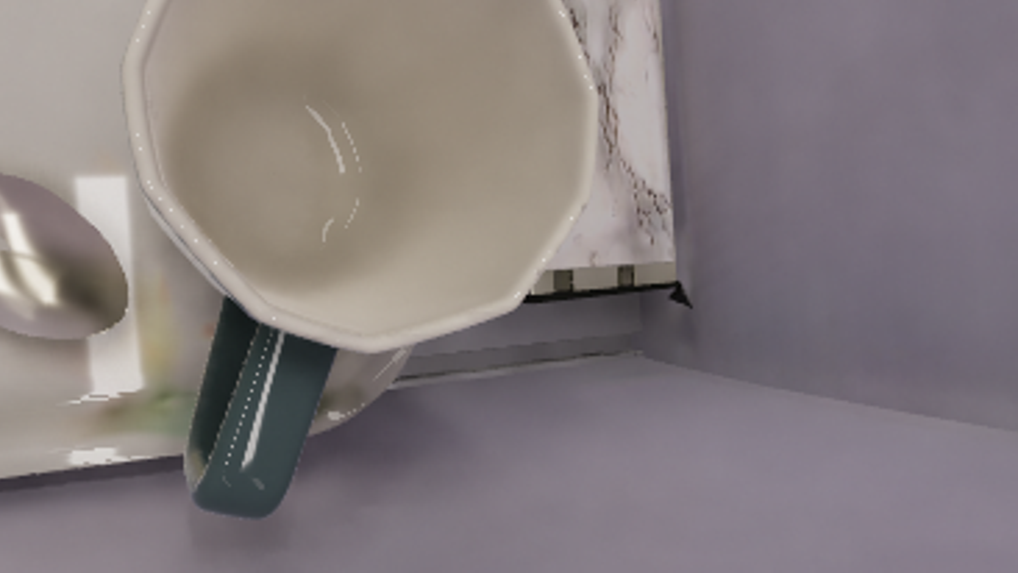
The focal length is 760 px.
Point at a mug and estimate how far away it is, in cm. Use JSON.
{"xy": [360, 201], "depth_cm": 23.4}
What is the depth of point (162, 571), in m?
0.147
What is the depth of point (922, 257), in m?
0.223
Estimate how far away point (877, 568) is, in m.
0.131
